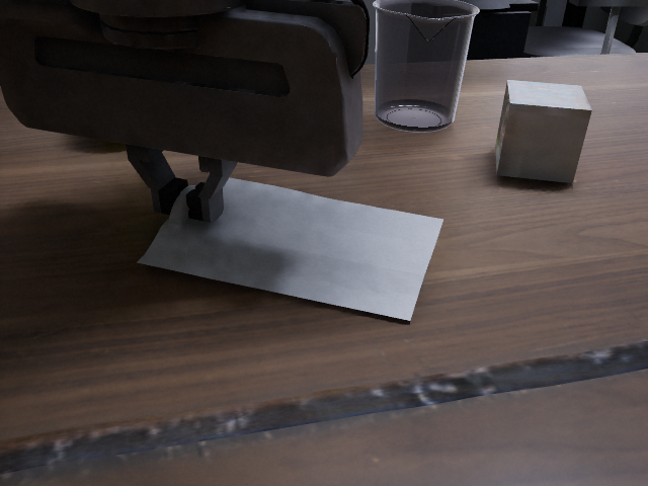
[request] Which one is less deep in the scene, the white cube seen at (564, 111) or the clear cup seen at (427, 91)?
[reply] The white cube.
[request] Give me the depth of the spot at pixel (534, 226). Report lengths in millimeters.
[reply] About 373 mm.
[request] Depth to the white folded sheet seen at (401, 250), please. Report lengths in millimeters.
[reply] About 342 mm.
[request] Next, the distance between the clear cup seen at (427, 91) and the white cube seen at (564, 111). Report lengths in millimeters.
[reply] About 109 mm.
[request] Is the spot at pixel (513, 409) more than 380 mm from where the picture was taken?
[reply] No.
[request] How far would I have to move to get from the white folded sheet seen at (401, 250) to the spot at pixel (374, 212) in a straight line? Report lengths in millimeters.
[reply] About 48 mm.
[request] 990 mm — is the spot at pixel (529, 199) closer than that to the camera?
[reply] Yes.
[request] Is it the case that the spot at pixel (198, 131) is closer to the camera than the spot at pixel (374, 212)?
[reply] Yes.
